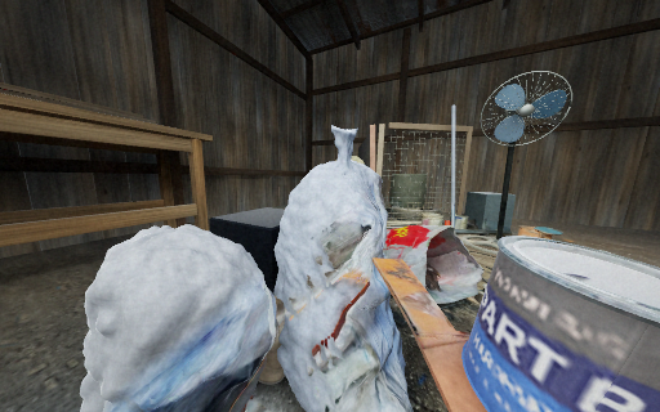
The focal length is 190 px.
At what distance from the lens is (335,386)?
31.0 centimetres

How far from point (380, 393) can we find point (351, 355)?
89mm

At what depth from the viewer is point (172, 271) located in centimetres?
24.5

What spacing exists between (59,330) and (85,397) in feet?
1.94

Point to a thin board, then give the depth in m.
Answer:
(431, 328), 0.190 m

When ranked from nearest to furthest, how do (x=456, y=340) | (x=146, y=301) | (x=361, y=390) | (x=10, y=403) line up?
1. (x=456, y=340)
2. (x=146, y=301)
3. (x=361, y=390)
4. (x=10, y=403)

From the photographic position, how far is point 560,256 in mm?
132

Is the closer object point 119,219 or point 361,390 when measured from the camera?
point 361,390

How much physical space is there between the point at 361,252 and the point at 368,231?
0.04 metres

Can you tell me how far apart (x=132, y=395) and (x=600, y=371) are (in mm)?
398

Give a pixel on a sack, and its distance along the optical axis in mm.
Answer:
[183,321], 230 mm

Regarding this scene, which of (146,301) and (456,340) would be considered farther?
(146,301)

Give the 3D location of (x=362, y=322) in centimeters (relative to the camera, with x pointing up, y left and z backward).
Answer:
(-21.5, -6.1, -35.4)

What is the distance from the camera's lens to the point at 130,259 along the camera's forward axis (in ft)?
0.80

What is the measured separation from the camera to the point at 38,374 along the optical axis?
0.44 m

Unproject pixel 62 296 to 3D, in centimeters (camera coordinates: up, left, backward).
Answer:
(-34.0, 100.1, -71.7)

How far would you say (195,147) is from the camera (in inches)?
50.40

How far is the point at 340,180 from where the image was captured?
1.299 feet

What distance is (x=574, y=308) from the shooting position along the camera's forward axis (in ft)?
0.31
